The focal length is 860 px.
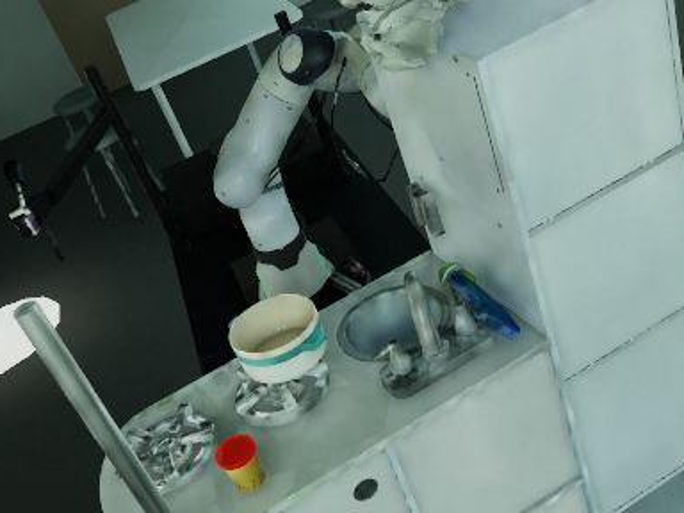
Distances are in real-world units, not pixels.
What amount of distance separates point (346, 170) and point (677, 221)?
4.601ft

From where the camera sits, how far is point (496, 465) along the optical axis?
1.14 m

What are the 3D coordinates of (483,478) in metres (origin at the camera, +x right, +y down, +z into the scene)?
(0.188, 0.295, 1.141)

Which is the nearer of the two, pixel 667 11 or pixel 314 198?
pixel 667 11

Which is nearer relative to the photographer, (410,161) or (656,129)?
(656,129)

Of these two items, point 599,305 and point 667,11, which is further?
point 599,305

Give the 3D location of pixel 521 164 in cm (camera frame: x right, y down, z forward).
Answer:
(20.1, -10.3, 96.6)

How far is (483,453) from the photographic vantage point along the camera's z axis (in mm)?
1122

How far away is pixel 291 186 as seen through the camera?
8.102 ft

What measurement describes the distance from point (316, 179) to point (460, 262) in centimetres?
129.8

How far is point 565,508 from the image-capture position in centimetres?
124.2

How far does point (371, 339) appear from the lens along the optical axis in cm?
126.1

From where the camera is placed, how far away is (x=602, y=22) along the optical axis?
0.94 metres

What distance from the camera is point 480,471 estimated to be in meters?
1.13

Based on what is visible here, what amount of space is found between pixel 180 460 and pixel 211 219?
1.41m

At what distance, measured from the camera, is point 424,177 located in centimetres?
118.6

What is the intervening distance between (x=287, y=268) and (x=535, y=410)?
0.86 meters
